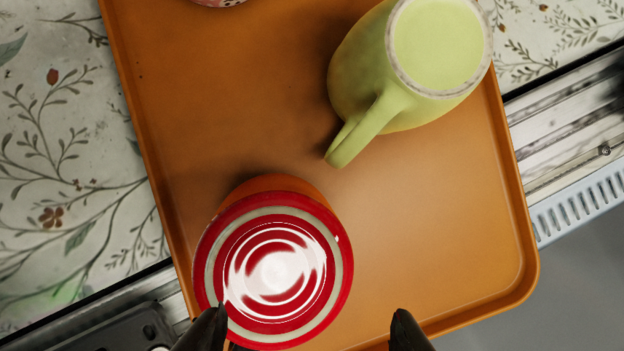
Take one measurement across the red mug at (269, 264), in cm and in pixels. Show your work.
Physical size ≈ 9.0 cm
Edges: (231, 192), (310, 340)
Size in the image = sqrt((310 - 231)^2 + (340 - 192)^2) = 168 px
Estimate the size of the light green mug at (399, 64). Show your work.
Physical size ≈ 11.3 cm
Edges: (330, 101), (487, 18)
Size in the image = sqrt((487 - 330)^2 + (101 - 18)^2) = 178 px
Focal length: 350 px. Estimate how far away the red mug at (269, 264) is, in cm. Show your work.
Depth = focal length * physical size / size in the image = 350 * 9.0 / 168 = 18.8 cm
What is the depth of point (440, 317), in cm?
28.0
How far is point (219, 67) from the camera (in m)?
0.25
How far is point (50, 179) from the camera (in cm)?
24.0
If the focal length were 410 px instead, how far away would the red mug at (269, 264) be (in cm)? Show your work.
Depth = focal length * physical size / size in the image = 410 * 9.0 / 168 = 22.0 cm
